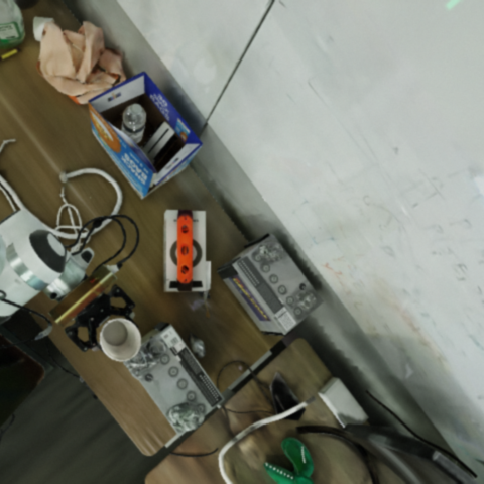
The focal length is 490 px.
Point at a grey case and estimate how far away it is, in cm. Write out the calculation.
Pixel: (275, 300)
Edges: (243, 251), (298, 323)
Apparent span = sqrt((298 - 243)^2 + (323 - 251)^2) = 91 px
Real span: about 24.3 cm
Depth = focal length * real span / apparent span = 490 * 24.3 / 91 = 130.8 cm
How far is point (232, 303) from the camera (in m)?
1.434
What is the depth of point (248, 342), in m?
1.430
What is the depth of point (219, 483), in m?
1.352
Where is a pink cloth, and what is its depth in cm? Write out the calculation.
Pixel: (92, 62)
Edges: (50, 82), (103, 35)
Apparent span = sqrt((103 - 50)^2 + (82 - 35)^2) = 71 px
Real span: about 20.3 cm
Depth = focal length * real span / apparent span = 490 * 20.3 / 71 = 140.1 cm
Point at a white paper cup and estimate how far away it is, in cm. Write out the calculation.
Pixel: (118, 343)
Edges: (120, 317), (120, 360)
Apparent span = 360 - 317 = 43 px
Real span: about 9.8 cm
Depth = focal length * real span / apparent span = 490 * 9.8 / 43 = 111.7 cm
